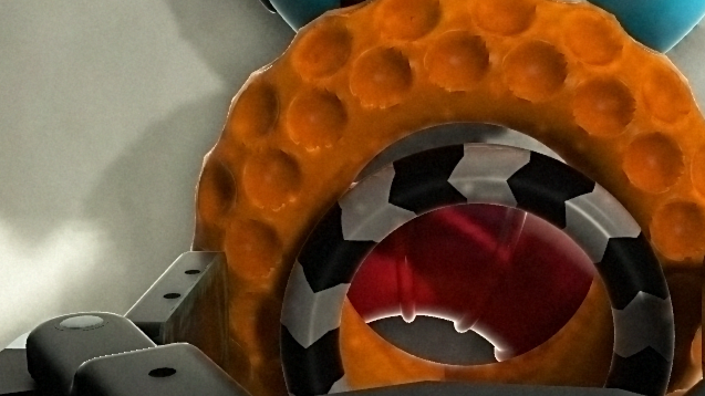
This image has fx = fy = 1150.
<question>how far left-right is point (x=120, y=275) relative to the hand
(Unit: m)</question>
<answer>0.068 meters left</answer>
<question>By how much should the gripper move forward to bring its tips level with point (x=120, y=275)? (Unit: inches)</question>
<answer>1.7 inches</answer>
